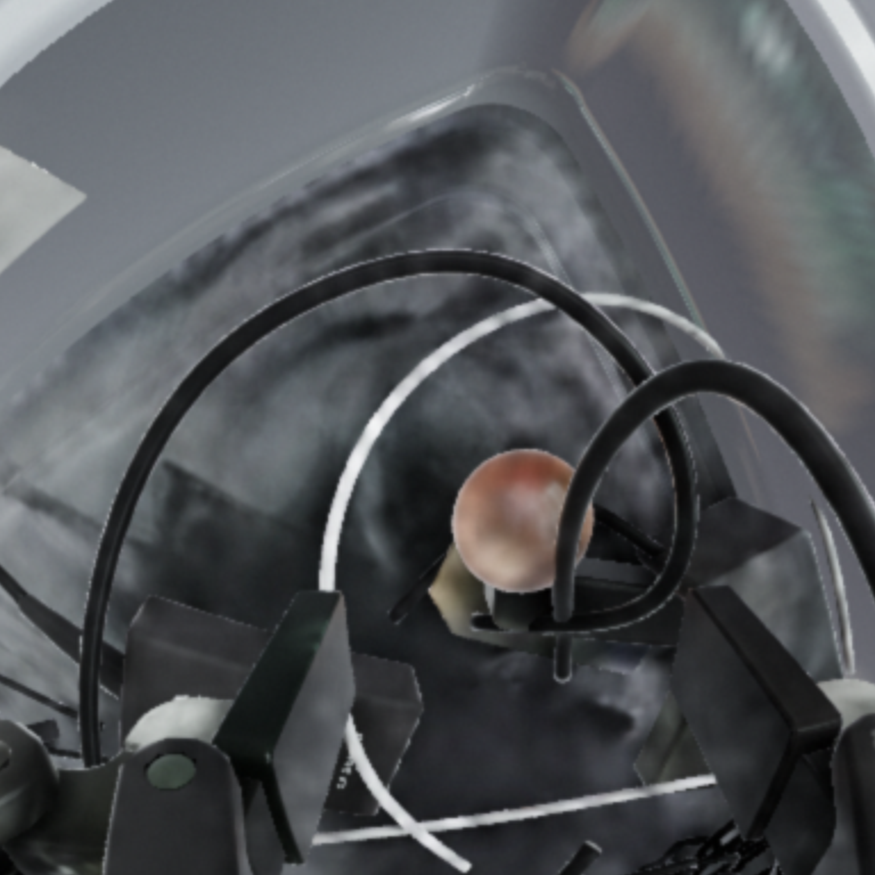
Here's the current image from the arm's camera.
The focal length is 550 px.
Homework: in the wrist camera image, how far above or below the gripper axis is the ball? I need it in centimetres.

Up by 0.9 cm.

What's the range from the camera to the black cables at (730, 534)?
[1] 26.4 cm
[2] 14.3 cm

2

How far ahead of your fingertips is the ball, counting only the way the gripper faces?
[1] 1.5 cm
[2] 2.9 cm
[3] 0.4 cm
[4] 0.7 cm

2

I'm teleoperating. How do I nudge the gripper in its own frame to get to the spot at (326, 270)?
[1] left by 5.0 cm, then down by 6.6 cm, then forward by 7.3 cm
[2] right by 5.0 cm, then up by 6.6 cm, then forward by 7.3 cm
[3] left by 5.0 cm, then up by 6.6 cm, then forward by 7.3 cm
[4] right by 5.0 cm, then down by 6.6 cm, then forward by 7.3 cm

3

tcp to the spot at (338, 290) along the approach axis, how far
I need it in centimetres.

2.9 cm.

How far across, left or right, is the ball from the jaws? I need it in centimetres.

Left by 0.5 cm.

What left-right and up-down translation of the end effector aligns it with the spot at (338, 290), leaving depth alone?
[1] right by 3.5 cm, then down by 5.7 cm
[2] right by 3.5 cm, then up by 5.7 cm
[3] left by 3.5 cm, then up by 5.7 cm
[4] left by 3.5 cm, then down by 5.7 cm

3

